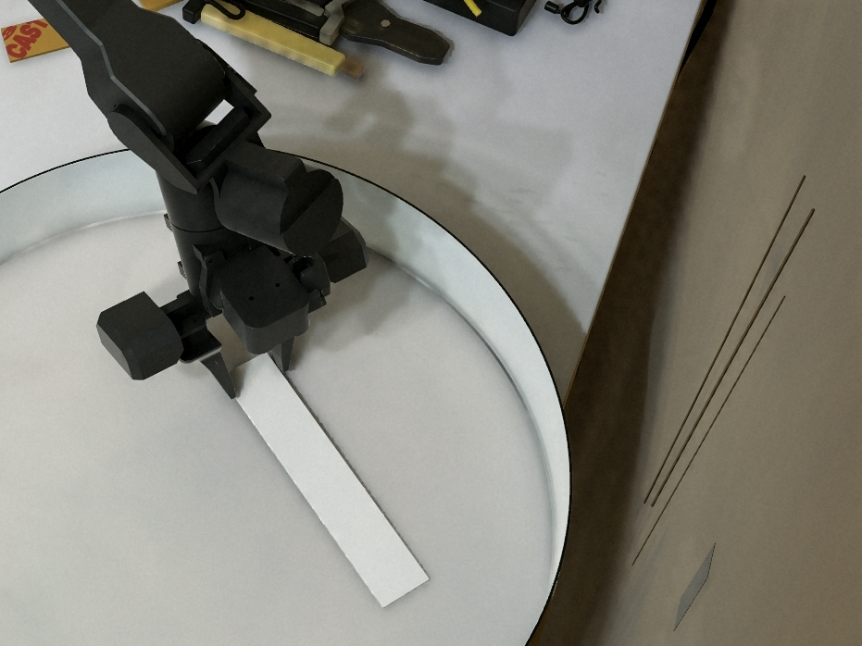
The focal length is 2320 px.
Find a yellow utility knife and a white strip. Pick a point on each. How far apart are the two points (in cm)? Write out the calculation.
Yellow utility knife: pixel (268, 35), depth ≈ 179.0 cm
White strip: pixel (259, 390), depth ≈ 163.8 cm
Difference in the image plane ≈ 27.0 cm
Depth difference = 179.0 - 163.8 = 15.2 cm
Distance = √(difference in the image plane² + depth difference²) = √(27.0² + 15.2²) = 31.0 cm
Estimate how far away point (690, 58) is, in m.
2.17
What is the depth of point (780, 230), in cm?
125.4
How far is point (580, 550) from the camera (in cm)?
191.0
